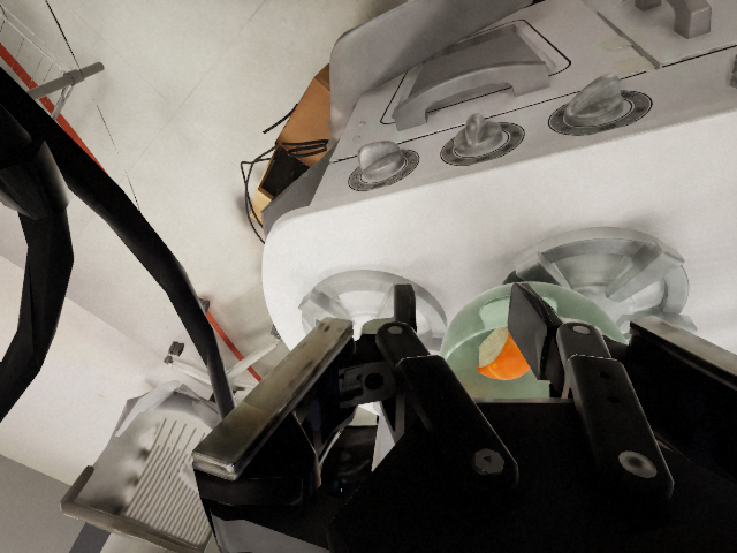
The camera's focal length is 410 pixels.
Q1. How far off is the oven knob at (606, 105) from whoever took this picture, in centimeters?
A1. 25.4 centimeters

Q2. closest to cam between the point at (486, 447) and the point at (510, 264)?
A2. The point at (486, 447)

Q3. which of the point at (282, 134) and the point at (656, 243) does the camera see from farther away
A3. The point at (282, 134)

Q4. What distance separates the point at (590, 67) from the camera, in centimeters?
A4. 31.9 centimeters

